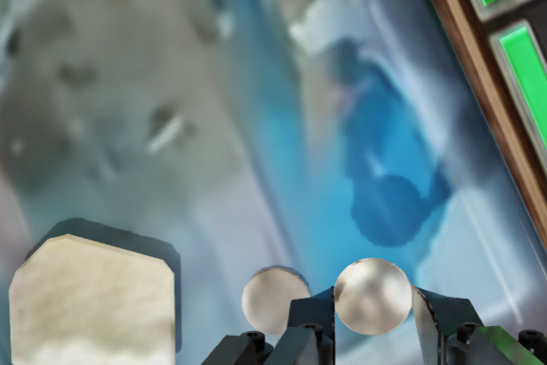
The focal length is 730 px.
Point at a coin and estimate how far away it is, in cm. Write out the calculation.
Position in the image: (379, 309)
Edges: (373, 258), (373, 335)
Size in the image = 335 - 258 = 77 px
True size ≈ 2.5 cm
Distance = focal length * true size / size in the image = 730 * 2.5 / 77 = 23.7 cm
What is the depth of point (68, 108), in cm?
26.1
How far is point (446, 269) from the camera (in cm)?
25.9
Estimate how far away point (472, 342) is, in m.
0.153
